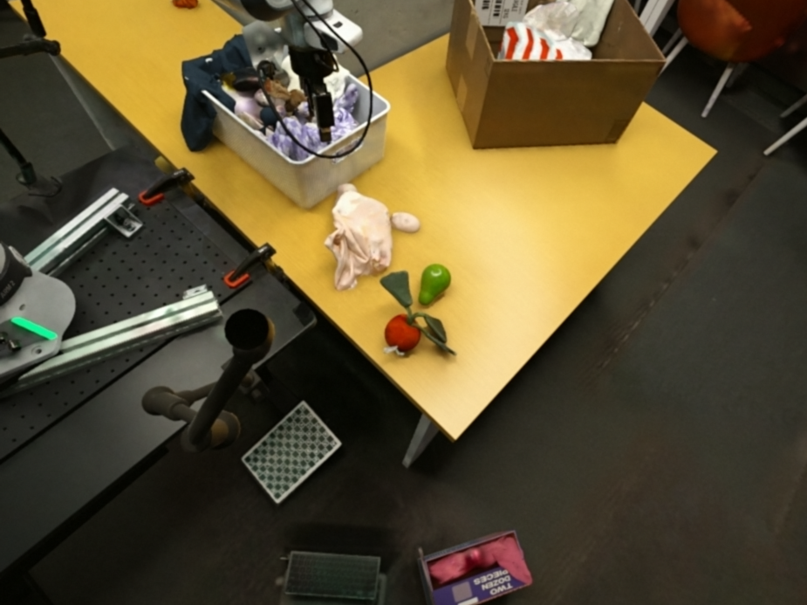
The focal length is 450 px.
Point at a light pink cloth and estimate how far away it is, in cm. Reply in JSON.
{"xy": [373, 243], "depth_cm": 99.2}
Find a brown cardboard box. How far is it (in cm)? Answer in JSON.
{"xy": [575, 106], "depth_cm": 119.6}
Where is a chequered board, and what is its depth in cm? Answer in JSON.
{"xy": [283, 444], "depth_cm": 143.1}
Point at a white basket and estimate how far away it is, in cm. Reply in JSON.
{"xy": [307, 183], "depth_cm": 99.9}
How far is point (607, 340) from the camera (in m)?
1.910
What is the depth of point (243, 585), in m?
1.320
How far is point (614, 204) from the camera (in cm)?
124.3
